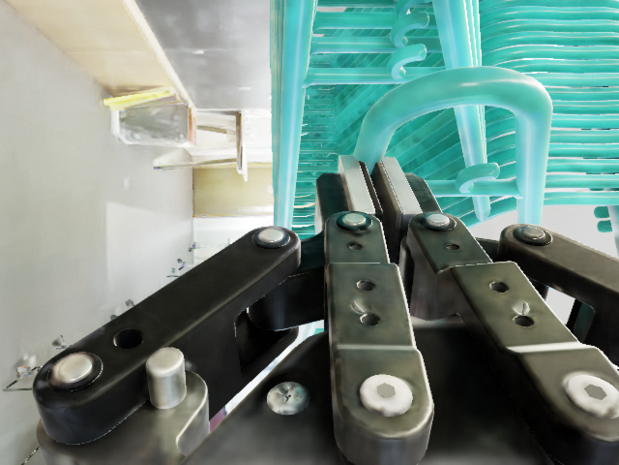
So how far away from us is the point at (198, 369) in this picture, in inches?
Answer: I'd say 3.9 inches.
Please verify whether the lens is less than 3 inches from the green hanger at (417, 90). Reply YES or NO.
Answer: NO
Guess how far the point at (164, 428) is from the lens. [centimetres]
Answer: The point at (164, 428) sits about 8.4 centimetres away.
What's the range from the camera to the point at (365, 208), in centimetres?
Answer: Roughly 13.3 centimetres.
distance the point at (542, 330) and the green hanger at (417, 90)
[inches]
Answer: approx 2.5 inches
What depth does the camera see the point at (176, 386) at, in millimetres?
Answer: Estimated at 86 millimetres.
